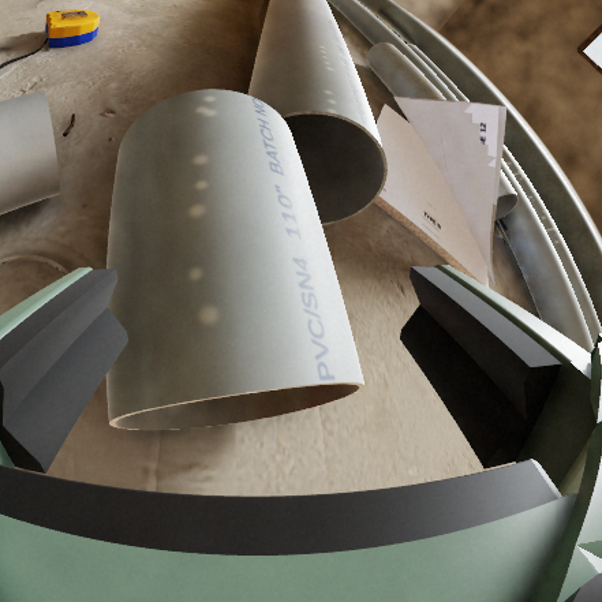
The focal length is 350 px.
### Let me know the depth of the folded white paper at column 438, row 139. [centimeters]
39.2 cm

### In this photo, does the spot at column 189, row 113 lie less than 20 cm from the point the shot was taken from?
Yes

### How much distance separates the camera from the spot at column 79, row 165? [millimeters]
223 mm

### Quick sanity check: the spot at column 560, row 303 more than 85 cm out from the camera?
No

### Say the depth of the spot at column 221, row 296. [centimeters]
10.7 cm

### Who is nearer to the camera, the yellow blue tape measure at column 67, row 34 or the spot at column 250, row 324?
The spot at column 250, row 324

